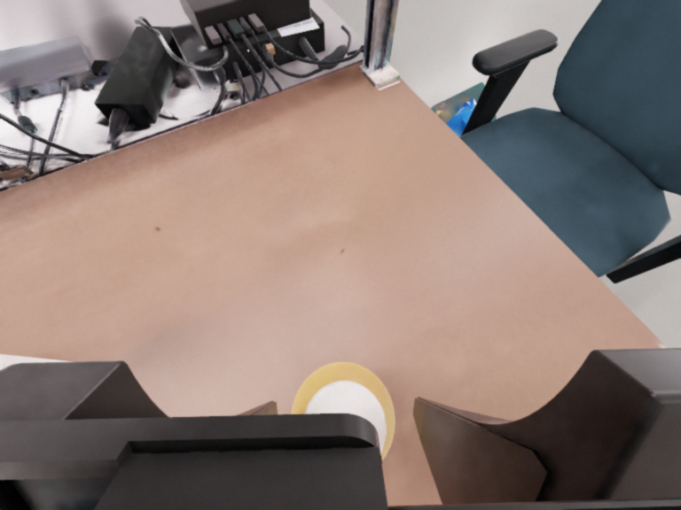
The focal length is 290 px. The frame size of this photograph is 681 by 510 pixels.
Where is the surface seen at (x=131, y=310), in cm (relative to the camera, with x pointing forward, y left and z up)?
(33.9, 24.3, -6.5)

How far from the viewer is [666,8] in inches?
24.01

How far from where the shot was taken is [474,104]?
1201 millimetres

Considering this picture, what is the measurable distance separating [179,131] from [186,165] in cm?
6.4

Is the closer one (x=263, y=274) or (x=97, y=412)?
(x=97, y=412)

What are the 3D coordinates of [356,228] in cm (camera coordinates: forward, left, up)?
(38.7, -2.1, 3.5)

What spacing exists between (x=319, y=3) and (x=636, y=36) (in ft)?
2.350

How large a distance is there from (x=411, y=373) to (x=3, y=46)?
0.901 meters

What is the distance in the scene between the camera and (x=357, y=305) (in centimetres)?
34.3

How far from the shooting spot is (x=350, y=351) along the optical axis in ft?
1.052

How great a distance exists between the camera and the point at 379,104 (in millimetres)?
490

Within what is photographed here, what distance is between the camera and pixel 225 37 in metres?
0.426

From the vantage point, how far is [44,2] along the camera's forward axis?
60.7 centimetres

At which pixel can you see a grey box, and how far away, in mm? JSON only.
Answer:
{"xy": [35, 79], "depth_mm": 470}

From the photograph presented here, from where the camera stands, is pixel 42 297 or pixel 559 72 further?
pixel 559 72

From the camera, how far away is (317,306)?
1.121 ft

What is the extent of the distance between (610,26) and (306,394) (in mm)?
1025
